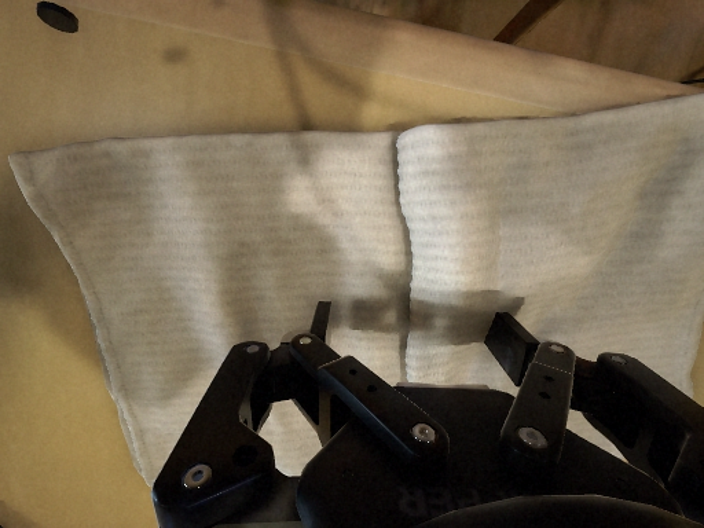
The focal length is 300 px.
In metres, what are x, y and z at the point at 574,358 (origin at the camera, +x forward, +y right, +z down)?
(0.110, 0.082, 0.035)

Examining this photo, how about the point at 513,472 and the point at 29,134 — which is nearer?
the point at 513,472

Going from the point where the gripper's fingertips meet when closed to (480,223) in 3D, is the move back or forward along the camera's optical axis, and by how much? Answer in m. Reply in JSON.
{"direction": "back", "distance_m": 0.043}

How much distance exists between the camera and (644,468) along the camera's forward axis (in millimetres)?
93

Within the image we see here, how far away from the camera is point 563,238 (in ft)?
0.451

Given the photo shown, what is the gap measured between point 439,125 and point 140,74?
13.4 centimetres

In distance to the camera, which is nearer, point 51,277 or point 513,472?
point 513,472

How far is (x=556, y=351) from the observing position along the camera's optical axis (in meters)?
0.113

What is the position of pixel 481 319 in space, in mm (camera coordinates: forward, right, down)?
(149, 65, 28)

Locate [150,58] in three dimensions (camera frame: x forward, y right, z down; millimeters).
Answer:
(133, -89, -91)

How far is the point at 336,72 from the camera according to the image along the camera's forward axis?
134 millimetres

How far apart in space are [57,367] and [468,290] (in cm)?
24.2

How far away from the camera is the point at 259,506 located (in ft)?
0.218

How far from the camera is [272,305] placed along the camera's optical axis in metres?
0.160

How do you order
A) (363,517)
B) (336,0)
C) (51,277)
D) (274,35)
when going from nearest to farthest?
(363,517), (274,35), (51,277), (336,0)

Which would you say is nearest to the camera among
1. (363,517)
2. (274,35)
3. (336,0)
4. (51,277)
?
(363,517)

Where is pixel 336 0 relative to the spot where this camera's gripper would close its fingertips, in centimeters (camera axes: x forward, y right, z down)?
(58.9, -7.1, -69.6)

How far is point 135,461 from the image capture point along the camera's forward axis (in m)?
0.195

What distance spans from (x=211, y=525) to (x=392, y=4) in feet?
3.311

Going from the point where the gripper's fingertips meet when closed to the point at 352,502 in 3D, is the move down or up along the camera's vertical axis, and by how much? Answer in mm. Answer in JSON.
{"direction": "down", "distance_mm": 22}

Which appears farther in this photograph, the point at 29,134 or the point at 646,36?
the point at 646,36

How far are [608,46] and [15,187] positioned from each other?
118.2 centimetres

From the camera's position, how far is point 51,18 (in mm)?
100

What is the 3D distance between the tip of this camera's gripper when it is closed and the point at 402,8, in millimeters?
906

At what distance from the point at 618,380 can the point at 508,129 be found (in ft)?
0.330

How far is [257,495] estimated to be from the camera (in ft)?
0.219

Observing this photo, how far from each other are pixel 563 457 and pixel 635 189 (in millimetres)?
132
